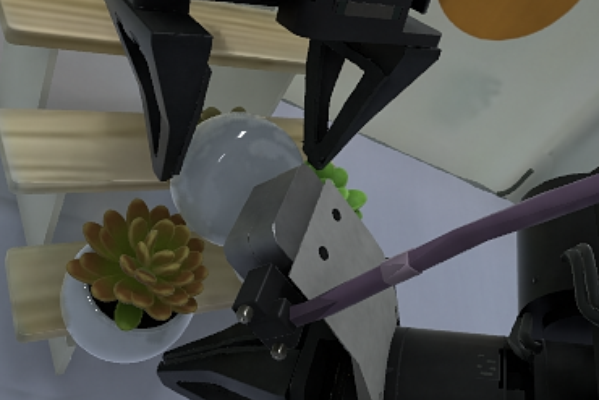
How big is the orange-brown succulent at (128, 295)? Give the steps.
True span ≈ 7.6 cm
Edge pixels: (107, 361), (158, 205)
Apparent span = √((158 − 107)² + (361 − 205)²) = 164 px
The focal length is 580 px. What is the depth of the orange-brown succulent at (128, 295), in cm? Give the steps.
Depth = focal length × true span / apparent span = 580 × 7.6 / 164 = 26.9 cm
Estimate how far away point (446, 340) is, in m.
0.220
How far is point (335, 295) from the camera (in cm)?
16.4
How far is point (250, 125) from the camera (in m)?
0.260
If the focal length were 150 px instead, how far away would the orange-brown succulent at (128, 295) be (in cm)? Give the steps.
Depth = focal length × true span / apparent span = 150 × 7.6 / 164 = 7.0 cm
